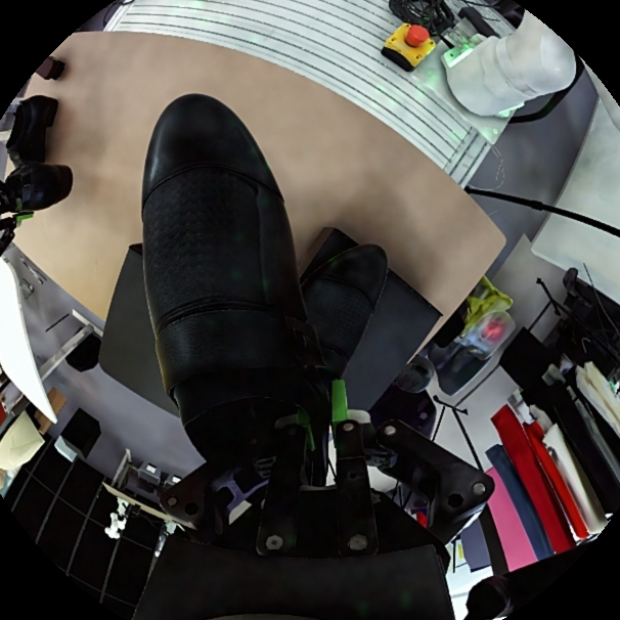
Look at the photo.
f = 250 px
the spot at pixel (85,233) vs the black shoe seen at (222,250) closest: the black shoe seen at (222,250)
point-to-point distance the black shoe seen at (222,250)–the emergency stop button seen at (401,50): 508 mm
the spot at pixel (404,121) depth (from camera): 373 mm
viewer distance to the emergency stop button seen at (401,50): 256 mm
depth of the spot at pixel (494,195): 597 mm
